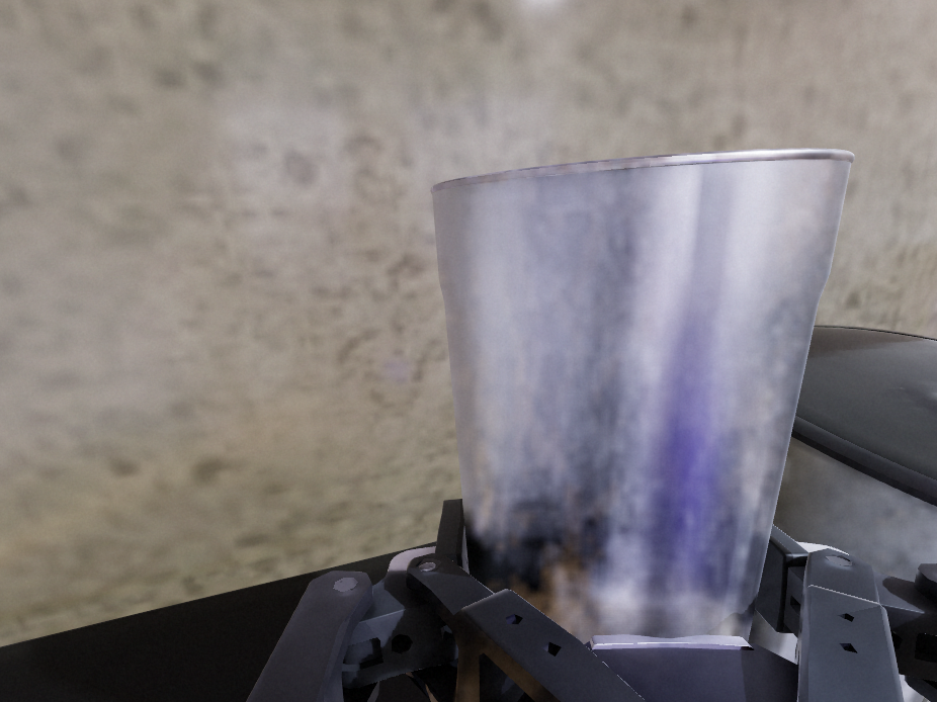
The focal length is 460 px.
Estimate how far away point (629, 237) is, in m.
0.069
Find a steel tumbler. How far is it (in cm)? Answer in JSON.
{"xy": [655, 395], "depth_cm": 7.7}
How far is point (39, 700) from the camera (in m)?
0.191
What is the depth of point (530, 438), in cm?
8.8
